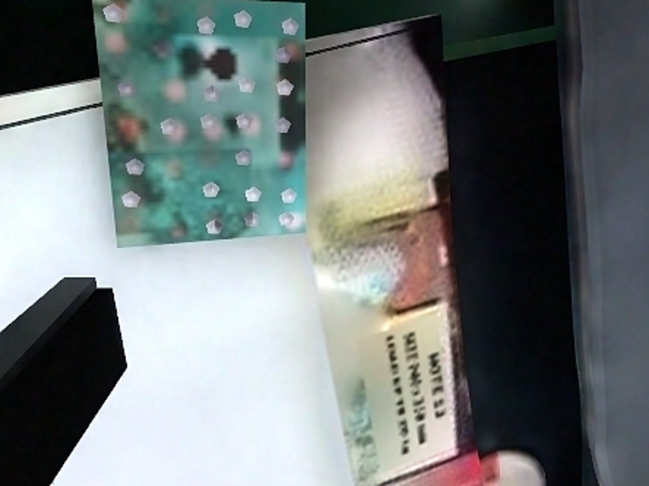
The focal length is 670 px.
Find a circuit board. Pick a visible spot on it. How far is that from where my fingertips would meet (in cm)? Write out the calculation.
Where the fingertips would meet: pixel (395, 326), depth: about 8.9 cm
Circuit board: pixel (187, 97), depth: about 14.2 cm
Forward = object depth - fingertip depth = 14.2 - 8.9 = 5.3 cm
Right of the fingertips: about -4.4 cm
Down from the fingertips: about -4.2 cm
Total distance = sqrt(forward^2 + right^2 + down^2) = sqrt(5.3^2 + (-4.4)^2 + (-4.2)^2) = 8.1 cm
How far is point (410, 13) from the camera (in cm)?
95.4
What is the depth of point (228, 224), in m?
0.154
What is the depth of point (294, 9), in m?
0.145
